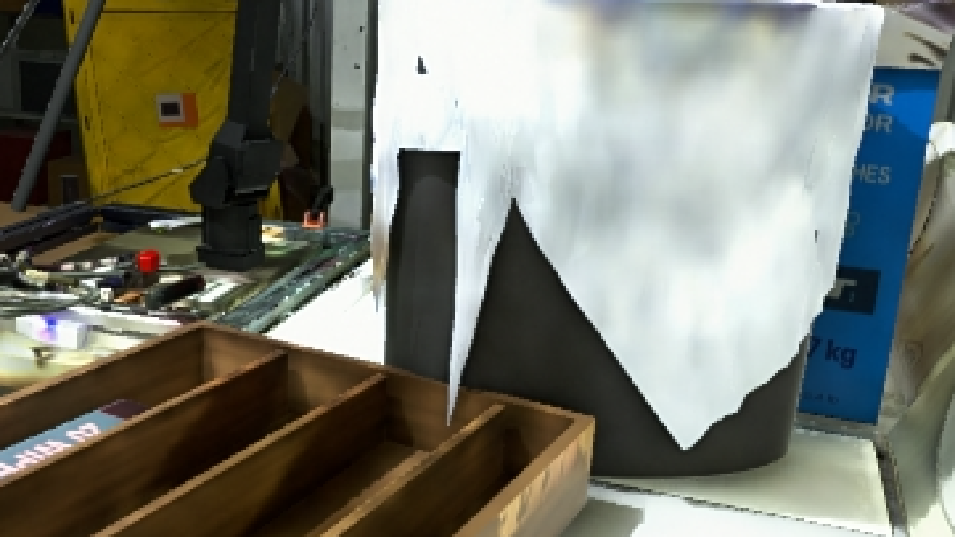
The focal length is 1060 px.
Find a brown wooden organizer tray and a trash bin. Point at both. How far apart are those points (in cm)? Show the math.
Brown wooden organizer tray: at (334, 519), depth ≈ 53.3 cm
Trash bin: at (675, 152), depth ≈ 53.9 cm
Offset in the image plane ≈ 25.3 cm
Depth offset = 53.9 − 53.3 = 0.6 cm
Total distance = √(offset in the image plane² + depth offset²) = √(25.3² + 0.6²) = 25.3 cm
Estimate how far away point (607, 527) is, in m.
0.56
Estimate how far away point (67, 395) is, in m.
0.58
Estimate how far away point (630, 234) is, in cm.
55.2
